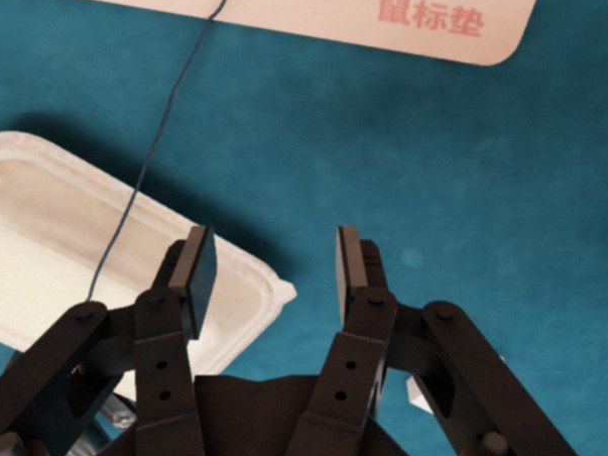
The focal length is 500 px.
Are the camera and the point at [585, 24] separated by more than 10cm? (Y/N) Y
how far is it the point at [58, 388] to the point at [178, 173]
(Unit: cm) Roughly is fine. About 18cm, straight-line.
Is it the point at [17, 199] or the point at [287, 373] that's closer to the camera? The point at [17, 199] is the nearer one.
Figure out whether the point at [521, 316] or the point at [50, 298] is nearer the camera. The point at [50, 298] is nearer.
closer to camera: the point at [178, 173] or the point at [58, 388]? The point at [58, 388] is nearer the lens.
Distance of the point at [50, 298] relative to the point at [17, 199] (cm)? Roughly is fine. approx 5cm
